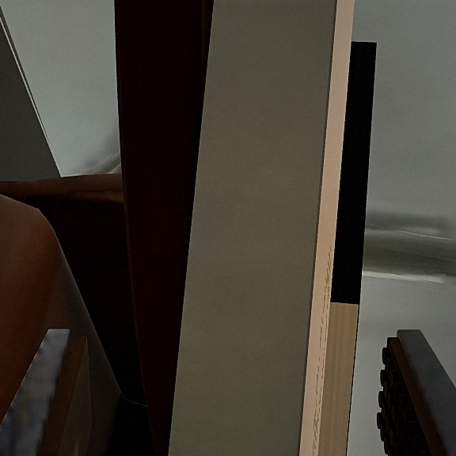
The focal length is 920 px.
My fingers reach the point at (324, 80) once I move 2 cm to the right, 5 cm up and 2 cm forward.
My fingers reach the point at (316, 94) once I move 2 cm to the right, 5 cm up and 2 cm forward.
The gripper's remaining advance to be level with the point at (240, 240) is 1 cm.
